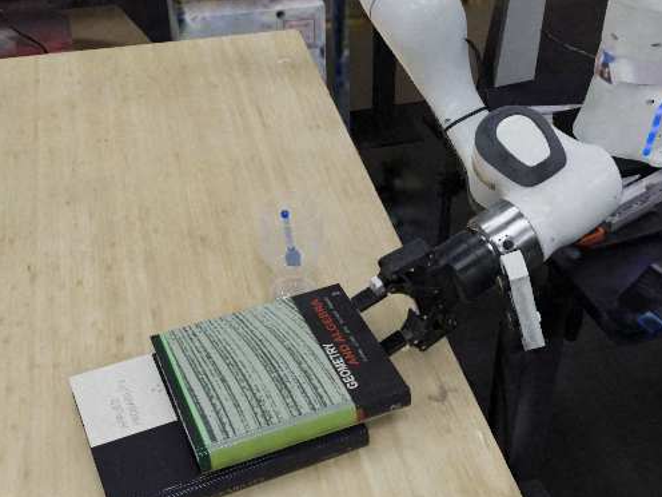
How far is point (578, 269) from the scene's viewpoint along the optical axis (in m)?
1.207

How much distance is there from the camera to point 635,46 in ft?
3.959

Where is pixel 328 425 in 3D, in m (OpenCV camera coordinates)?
(-0.002, 0.188, 0.980)

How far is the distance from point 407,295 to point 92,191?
0.594 metres

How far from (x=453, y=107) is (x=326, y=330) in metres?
0.358

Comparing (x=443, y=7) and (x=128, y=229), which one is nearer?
(x=443, y=7)

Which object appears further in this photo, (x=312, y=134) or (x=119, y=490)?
(x=312, y=134)

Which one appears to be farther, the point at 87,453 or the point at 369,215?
the point at 369,215

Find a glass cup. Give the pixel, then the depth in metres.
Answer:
(298, 250), 1.135 metres

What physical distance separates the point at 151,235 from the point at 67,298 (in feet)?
0.542

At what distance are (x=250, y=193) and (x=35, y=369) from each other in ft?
1.461

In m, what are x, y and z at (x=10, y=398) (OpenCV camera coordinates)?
(-0.377, 0.176, 1.076)

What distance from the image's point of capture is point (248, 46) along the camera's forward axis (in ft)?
5.947

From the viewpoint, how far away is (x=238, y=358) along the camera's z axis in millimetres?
1043

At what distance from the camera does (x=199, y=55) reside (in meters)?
1.781

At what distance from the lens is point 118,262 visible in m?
1.280

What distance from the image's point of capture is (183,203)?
1.392 m

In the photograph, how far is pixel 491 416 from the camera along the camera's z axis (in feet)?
5.559
